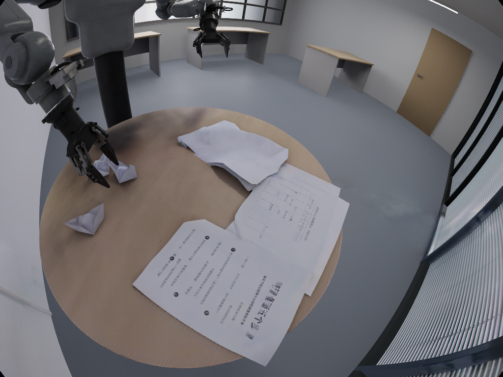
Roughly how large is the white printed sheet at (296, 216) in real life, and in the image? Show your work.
Physical size ≈ 20.7 cm
Endpoints: (249, 194), (327, 231)
Size in the image = √((327 - 249)² + (231 - 194)²) = 86 px
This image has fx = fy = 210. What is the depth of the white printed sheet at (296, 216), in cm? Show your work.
Depth = focal length · physical size / size in the image = 210 · 20.7 / 86 = 50.5 cm
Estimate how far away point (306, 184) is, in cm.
57.4
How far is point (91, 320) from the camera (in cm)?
26.0
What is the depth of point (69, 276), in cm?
30.1
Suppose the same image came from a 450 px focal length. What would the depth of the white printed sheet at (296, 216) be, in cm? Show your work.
Depth = focal length · physical size / size in the image = 450 · 20.7 / 86 = 108.3 cm
